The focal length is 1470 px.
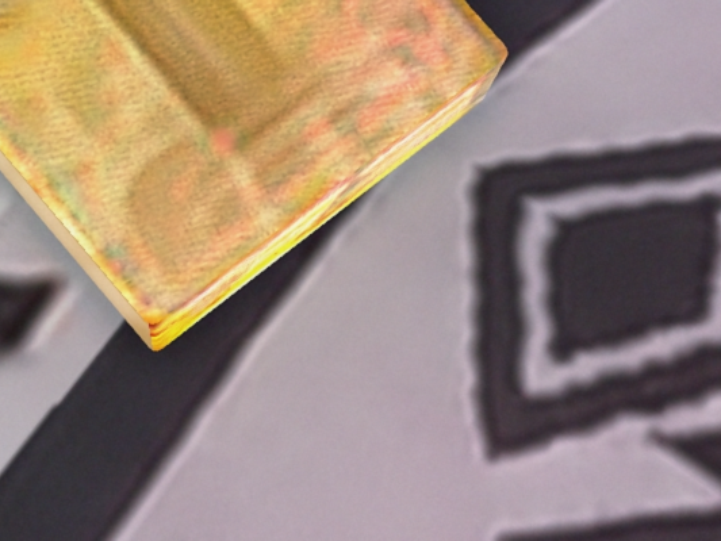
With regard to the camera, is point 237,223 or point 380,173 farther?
point 380,173

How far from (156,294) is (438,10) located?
0.229ft

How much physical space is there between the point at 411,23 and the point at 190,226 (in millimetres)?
53

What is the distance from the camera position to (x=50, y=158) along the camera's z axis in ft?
0.792

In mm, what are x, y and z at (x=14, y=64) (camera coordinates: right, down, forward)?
(-58, -34, 245)

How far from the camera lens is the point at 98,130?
0.799 ft

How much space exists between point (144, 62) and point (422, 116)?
0.157 ft

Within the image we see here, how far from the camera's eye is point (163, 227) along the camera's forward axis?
9.49 inches

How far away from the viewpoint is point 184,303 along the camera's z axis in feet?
0.785

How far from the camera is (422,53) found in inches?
9.96

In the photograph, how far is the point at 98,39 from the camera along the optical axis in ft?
0.811

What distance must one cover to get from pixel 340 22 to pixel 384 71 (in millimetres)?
12

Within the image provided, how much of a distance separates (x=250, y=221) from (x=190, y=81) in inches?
1.03

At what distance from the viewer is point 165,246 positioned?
0.788ft

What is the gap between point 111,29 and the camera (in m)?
0.248

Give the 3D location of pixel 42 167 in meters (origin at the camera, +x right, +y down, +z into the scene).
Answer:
(-0.052, -0.017, 0.241)

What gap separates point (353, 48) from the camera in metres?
0.252

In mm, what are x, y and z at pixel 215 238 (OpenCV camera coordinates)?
(-24, -5, 241)

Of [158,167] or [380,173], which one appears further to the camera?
[380,173]

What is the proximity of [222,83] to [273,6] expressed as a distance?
0.017 metres
